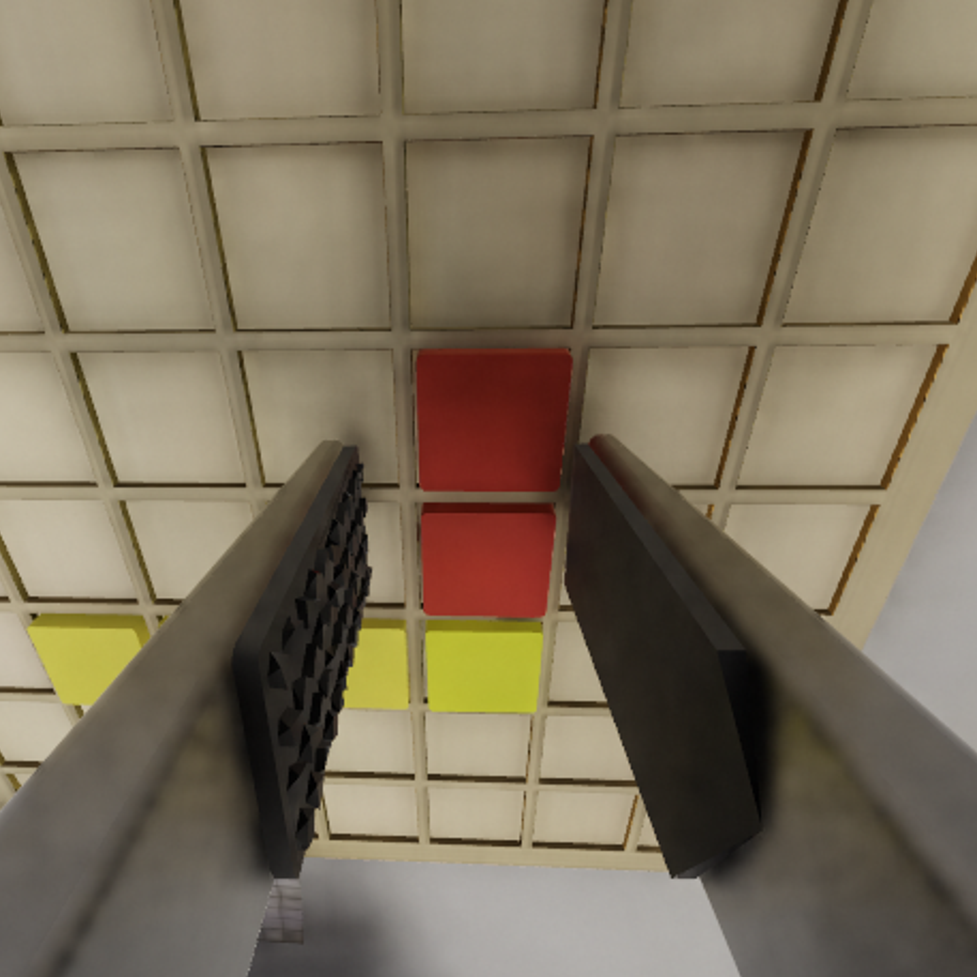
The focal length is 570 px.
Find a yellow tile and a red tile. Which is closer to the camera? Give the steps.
Yellow tile: at (482, 653), depth ≈ 12.3 cm
Red tile: at (462, 417), depth ≈ 9.6 cm
Compare the depths: 9.6 < 12.3
Closer: red tile
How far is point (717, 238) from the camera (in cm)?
8.6
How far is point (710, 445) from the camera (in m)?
0.102
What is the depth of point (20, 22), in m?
0.077
